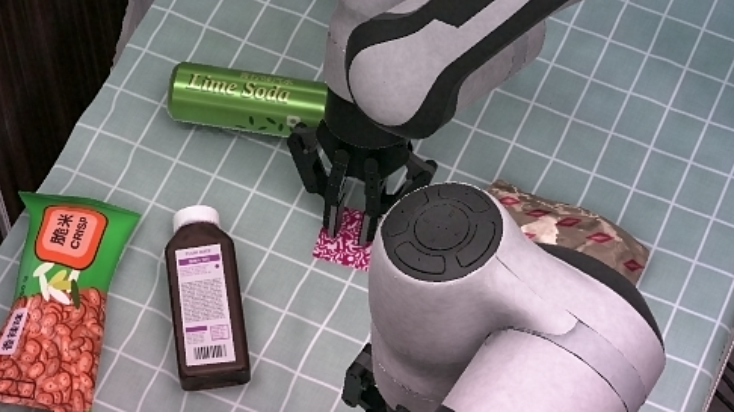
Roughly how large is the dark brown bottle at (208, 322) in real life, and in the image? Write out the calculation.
Physical size ≈ 14.7 cm
Edge pixels: (196, 222), (216, 387)
Size in pixels = √((216 - 196)² + (387 - 222)²) = 166 px
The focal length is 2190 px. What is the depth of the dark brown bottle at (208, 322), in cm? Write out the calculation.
Distance from the camera = focal length · physical size / size in pixels = 2190 · 14.7 / 166 = 193.9 cm
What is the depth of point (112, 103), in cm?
202.3
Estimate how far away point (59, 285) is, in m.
1.87
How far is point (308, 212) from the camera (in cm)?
196.0
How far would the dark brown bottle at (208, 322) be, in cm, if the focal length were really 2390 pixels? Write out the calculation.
Distance from the camera = focal length · physical size / size in pixels = 2390 · 14.7 / 166 = 211.6 cm
